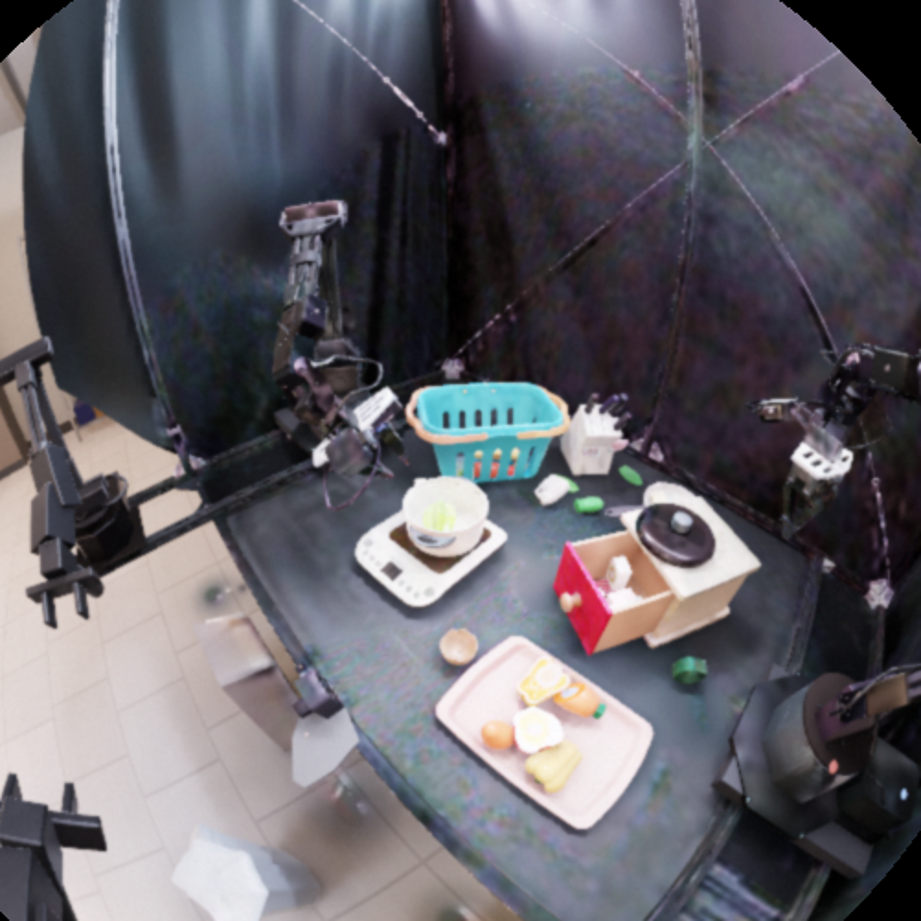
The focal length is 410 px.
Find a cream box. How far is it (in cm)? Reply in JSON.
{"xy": [664, 589], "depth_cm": 46.5}
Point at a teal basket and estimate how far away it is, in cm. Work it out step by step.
Position in the image: (543, 407)
Edge pixels: (419, 436), (569, 427)
Apparent size = √((569 − 419)² + (436 − 427)²) = 150 px
Real size ≈ 24.7 cm
Distance = focal length × real size / apparent size = 410 × 24.7 / 150 = 67.5 cm
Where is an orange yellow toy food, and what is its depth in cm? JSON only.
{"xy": [548, 686], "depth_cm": 40.7}
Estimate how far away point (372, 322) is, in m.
0.93
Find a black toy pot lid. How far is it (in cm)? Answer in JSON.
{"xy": [682, 532], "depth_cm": 44.0}
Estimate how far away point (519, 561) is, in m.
0.59
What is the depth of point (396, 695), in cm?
43.1
